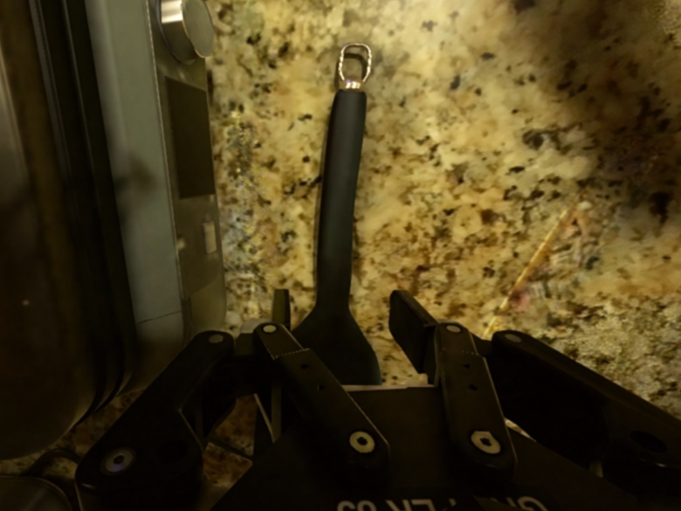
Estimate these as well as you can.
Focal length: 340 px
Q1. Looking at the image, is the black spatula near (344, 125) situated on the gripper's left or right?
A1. right

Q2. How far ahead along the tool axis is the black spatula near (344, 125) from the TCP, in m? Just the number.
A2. 0.071

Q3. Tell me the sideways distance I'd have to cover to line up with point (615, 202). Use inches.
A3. right by 7.7

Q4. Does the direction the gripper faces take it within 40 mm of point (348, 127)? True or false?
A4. false

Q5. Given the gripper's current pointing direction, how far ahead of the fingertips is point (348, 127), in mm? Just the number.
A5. 70

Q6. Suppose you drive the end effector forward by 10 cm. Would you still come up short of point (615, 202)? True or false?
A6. false

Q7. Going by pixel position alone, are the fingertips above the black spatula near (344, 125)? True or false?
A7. false

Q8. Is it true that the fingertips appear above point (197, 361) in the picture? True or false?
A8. true

